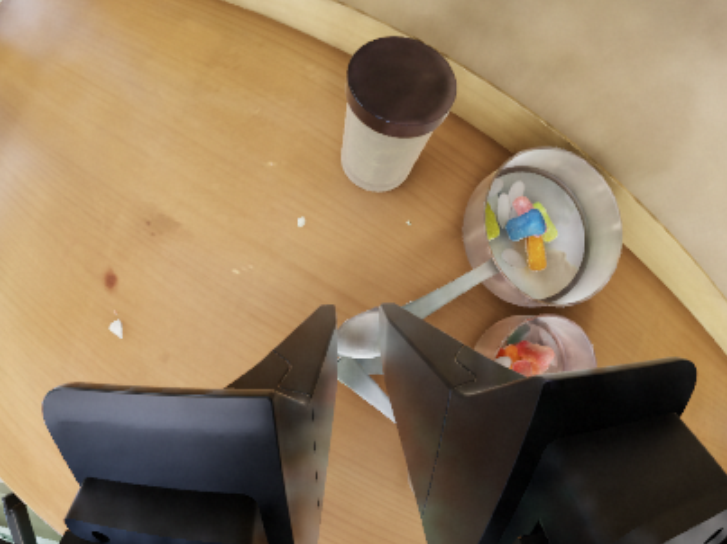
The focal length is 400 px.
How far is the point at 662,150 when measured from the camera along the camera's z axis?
0.160 meters

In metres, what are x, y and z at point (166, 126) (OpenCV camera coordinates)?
(-0.122, -0.093, 0.222)

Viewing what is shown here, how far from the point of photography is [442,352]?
74 mm

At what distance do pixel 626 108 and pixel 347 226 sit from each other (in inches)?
6.40

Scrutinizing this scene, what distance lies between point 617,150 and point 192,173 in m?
0.242

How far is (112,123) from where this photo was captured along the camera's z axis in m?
0.219

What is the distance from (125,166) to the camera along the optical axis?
0.710 ft

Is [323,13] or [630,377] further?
[323,13]

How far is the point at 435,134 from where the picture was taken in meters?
0.238

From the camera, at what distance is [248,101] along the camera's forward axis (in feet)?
0.750

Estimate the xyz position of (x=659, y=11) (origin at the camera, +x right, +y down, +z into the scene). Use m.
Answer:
(0.116, -0.101, 0.104)

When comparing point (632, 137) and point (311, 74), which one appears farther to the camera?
point (311, 74)

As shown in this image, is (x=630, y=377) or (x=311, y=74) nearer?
(x=630, y=377)

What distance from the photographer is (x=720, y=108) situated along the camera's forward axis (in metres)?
0.117

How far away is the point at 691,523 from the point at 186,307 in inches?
8.98

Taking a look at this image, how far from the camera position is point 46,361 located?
196 mm

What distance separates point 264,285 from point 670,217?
243mm
